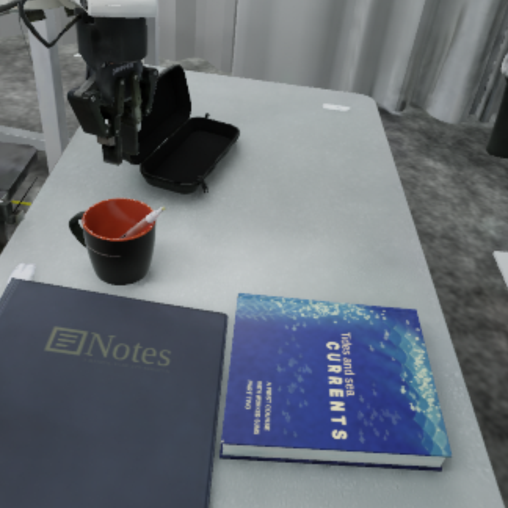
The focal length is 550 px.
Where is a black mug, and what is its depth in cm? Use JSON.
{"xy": [124, 267], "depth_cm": 70.2}
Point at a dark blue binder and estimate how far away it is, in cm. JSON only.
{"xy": [30, 477], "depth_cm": 49.4}
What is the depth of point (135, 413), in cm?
57.0
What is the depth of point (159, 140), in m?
0.97
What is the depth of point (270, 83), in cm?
132.5
